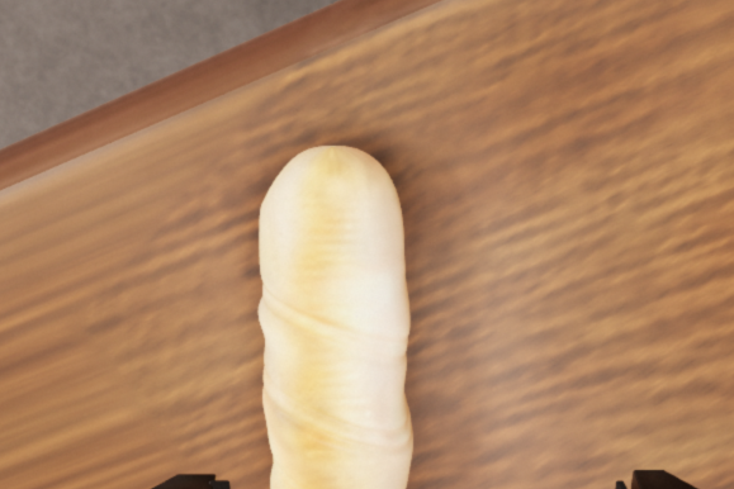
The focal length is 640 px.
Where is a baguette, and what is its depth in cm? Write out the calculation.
Pixel: (320, 487)
Edges: (263, 361), (406, 358)
Span in pixels = sqrt((406 - 263)^2 + (361 - 358)^2) = 143 px
Physical span: about 3.0 cm
Distance = focal length * physical span / span in pixels = 640 * 3.0 / 143 = 13.4 cm
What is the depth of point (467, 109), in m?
0.136
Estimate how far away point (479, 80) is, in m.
0.134
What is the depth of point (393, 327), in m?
0.129
